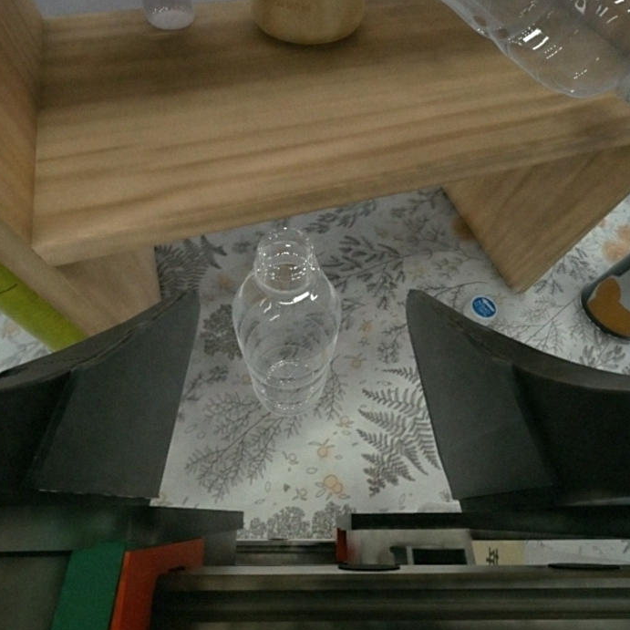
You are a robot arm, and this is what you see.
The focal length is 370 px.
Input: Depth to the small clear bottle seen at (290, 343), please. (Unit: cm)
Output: 19.4 cm
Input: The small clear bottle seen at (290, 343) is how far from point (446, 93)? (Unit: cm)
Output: 17.5 cm
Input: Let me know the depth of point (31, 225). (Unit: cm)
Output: 15.6 cm
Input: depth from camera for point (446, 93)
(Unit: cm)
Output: 21.7 cm
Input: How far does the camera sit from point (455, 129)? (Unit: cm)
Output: 20.2 cm
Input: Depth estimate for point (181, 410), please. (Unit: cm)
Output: 33.3 cm
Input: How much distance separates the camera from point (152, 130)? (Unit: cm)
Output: 18.9 cm
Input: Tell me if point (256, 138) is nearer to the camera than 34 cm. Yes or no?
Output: yes
